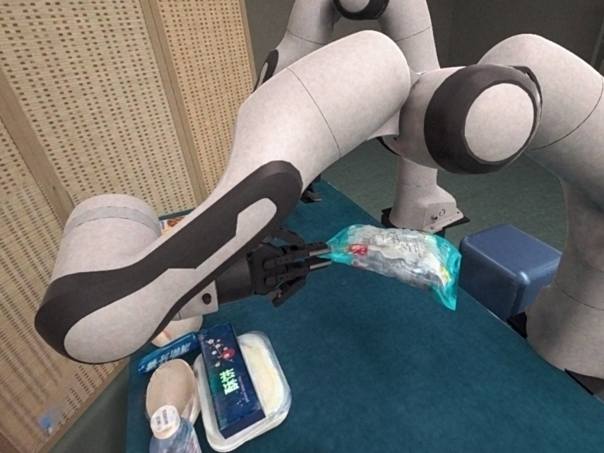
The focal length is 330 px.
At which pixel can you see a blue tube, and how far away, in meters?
(173,351), 0.674 meters

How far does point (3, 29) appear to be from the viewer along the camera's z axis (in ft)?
3.01

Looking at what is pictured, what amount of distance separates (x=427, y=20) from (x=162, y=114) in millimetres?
1005

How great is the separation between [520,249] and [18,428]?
1.63m

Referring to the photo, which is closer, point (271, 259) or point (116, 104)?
point (271, 259)

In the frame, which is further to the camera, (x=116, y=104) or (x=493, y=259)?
(x=116, y=104)

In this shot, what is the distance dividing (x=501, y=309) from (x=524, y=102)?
71.1 centimetres

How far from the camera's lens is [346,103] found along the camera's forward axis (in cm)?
30.7

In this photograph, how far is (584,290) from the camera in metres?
0.52

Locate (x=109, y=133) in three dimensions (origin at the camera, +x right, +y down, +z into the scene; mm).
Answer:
(-685, -332, 1190)

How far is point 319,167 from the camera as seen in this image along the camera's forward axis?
33.8 cm

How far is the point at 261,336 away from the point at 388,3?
718 millimetres

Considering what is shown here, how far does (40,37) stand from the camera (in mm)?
974

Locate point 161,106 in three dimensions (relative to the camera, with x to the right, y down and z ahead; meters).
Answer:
(-0.542, -0.465, 1.278)

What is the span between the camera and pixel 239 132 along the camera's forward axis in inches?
12.26

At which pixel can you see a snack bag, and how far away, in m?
(442, 266), 0.506 m

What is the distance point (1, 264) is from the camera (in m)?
1.03

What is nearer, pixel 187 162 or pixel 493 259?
pixel 493 259

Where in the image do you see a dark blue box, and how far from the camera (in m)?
(222, 350), 0.561 m

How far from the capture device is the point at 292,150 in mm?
303
